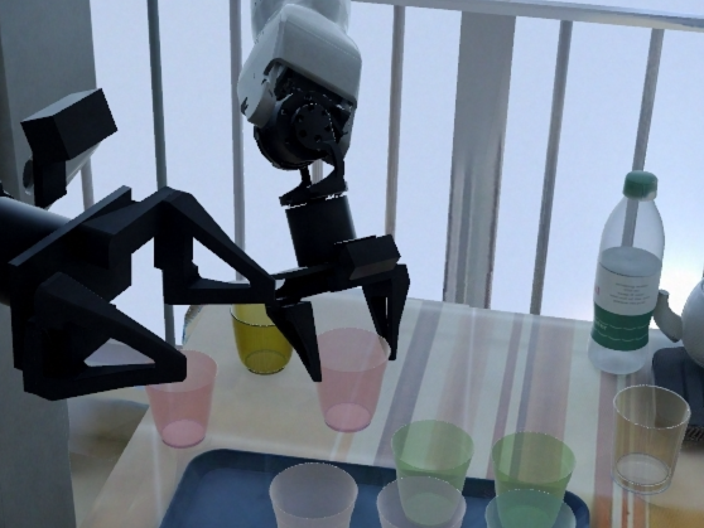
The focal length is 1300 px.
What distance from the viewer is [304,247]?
1.132m

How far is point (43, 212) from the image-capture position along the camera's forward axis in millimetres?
710

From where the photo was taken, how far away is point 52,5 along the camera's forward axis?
1054 mm

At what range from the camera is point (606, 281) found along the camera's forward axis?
52.43 inches

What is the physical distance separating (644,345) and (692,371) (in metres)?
0.055

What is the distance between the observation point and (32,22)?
1021 mm

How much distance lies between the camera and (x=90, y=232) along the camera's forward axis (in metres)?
0.688

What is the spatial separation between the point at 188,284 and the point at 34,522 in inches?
25.56

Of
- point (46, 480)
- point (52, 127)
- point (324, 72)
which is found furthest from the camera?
point (46, 480)

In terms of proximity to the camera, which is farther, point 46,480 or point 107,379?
point 46,480

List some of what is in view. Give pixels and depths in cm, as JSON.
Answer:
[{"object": "water bottle", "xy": [642, 224], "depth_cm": 129.5}, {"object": "clear round glass", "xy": [650, 471], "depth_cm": 119.0}, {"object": "pink plastic cup", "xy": [348, 376], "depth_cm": 113.1}]

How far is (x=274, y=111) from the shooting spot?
1.126m

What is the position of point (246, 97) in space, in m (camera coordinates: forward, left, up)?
(1.176, 0.096, 0.151)

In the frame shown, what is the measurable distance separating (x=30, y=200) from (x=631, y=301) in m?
0.618

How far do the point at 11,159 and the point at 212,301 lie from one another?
35.4 centimetres

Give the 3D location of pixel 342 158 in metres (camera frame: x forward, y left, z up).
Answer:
(1.118, 0.008, 0.092)

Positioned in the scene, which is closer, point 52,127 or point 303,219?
point 52,127

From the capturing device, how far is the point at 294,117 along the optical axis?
3.648ft
